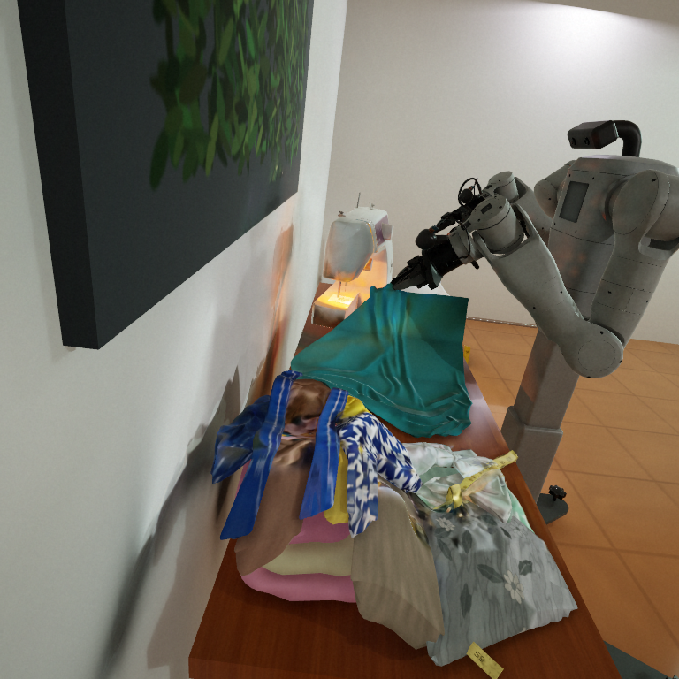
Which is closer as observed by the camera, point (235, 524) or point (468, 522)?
point (235, 524)

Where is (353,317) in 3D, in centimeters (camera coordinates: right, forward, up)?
(3.2, 104.6, 5.1)

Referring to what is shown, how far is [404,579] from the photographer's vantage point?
43.9cm

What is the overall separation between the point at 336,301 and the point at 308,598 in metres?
0.77

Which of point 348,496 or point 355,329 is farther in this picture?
point 355,329

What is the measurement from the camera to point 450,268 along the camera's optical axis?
94.1cm

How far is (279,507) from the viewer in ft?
1.41

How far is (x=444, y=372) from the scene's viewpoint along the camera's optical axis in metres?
1.01

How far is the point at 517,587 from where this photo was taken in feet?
1.65

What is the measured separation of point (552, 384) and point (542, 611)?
739 mm

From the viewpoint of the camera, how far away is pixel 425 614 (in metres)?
0.43

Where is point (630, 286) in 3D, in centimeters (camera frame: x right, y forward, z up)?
(53.9, 82.0, 9.7)

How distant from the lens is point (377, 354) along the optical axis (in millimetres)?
1017

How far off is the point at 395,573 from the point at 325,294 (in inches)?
32.53

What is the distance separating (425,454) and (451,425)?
0.618ft

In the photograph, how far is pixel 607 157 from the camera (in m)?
0.92

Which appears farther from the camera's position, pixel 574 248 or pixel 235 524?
pixel 574 248
